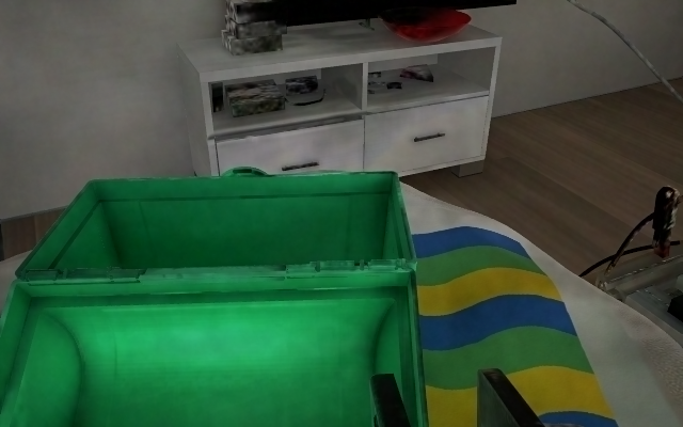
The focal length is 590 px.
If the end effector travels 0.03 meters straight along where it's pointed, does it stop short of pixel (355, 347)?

Yes.

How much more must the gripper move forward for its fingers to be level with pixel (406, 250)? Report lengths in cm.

~6.0 centimeters.

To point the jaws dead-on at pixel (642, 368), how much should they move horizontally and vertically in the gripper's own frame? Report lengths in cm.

10.2 centimeters right and 2.2 centimeters down.

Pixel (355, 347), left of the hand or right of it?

Left.

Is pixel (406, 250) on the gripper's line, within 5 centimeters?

Yes.

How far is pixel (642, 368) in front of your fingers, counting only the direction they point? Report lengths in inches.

~3.1 inches.

